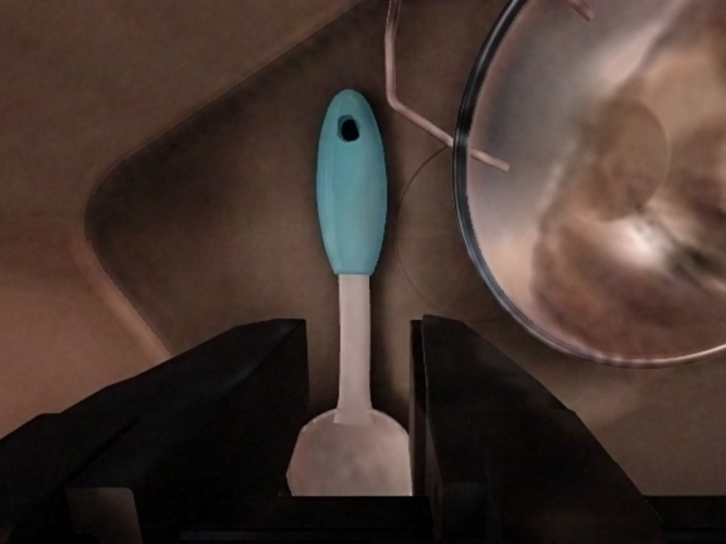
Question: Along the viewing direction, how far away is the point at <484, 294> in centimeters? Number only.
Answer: 11.3

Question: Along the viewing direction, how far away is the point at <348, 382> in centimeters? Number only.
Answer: 11.5

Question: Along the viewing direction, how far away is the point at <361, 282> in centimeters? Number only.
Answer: 10.8

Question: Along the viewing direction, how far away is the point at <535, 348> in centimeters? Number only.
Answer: 11.6

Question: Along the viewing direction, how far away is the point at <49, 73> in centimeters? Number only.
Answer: 7.2

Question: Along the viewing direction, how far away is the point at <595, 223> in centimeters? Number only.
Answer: 10.4

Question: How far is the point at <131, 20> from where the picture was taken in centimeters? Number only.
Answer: 6.9

